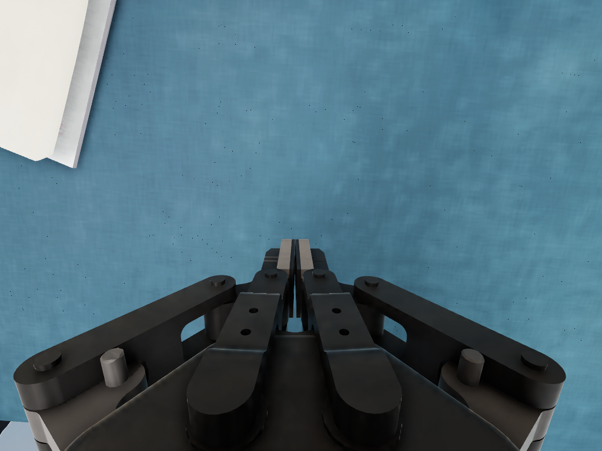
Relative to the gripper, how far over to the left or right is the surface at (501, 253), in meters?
Right: 0.163 m.
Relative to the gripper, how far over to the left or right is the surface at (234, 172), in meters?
Left: 0.046 m.
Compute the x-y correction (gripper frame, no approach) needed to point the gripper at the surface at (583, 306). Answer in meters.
Right: 0.237 m / down: 0.077 m.
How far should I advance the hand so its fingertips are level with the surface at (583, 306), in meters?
0.077 m.
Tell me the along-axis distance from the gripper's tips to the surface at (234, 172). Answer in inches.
3.7 in.
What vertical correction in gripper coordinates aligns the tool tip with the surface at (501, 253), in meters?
Down: 0.032 m.
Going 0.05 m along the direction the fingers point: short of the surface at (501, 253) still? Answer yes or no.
Yes.
